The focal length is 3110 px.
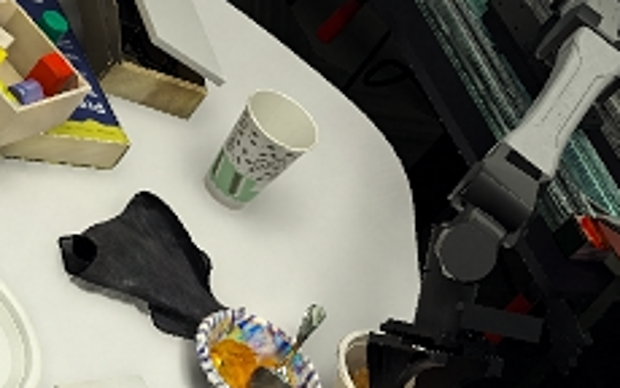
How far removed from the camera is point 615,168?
3720 mm

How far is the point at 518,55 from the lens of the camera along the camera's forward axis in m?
3.667

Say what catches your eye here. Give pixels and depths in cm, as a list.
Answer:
- patterned paper cup (289, 127): 337.4 cm

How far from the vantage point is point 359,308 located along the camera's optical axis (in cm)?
338.4

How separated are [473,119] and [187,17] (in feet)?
1.213

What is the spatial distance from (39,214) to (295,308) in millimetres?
314

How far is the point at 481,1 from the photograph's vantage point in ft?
12.249

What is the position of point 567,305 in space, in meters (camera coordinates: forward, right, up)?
(3.548, 0.294, -0.128)

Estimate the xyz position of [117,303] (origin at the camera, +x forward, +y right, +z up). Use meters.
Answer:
(3.142, -0.194, -0.110)

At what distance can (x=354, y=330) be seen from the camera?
334.9 centimetres

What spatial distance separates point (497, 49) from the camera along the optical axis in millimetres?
3716

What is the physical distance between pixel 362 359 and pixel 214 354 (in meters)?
0.194

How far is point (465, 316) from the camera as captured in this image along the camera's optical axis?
3.081 metres

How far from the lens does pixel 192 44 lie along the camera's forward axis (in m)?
3.424
